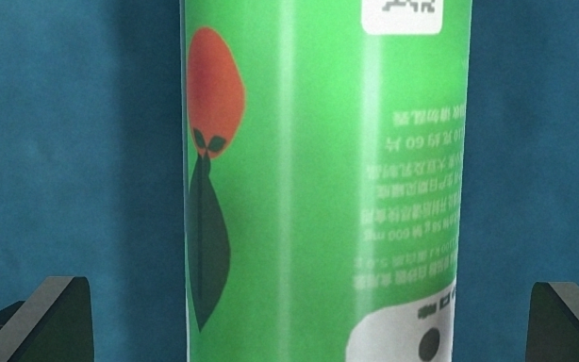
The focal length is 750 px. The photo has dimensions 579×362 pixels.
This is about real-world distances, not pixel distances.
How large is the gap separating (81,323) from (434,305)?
0.074 meters

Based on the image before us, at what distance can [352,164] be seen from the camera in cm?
14.7

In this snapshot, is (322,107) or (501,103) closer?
(322,107)

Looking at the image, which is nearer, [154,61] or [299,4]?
[299,4]

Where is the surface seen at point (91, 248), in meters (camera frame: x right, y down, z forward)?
(-0.054, 0.018, 0.206)

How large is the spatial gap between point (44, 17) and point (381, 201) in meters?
0.101

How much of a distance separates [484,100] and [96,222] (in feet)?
0.386

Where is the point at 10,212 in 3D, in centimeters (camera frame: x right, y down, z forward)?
(-7.4, 0.8, 19.9)

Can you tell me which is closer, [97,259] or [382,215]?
[382,215]

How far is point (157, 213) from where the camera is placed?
8.21 inches

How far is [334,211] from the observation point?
14.9 centimetres

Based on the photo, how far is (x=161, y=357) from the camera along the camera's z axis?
218 millimetres

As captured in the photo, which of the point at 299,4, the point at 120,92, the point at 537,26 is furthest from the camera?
the point at 537,26

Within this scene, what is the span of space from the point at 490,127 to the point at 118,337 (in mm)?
125

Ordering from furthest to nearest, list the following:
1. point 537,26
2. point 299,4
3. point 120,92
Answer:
1. point 537,26
2. point 120,92
3. point 299,4

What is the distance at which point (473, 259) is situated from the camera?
235 mm

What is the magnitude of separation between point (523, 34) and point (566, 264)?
76mm

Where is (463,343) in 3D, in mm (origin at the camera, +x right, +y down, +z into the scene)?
(56, 52, 241)

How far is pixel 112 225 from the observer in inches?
8.13

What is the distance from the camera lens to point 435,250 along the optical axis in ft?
0.527

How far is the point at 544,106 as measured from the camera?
0.230 m

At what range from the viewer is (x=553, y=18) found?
0.736 ft

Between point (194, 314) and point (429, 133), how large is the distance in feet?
0.219
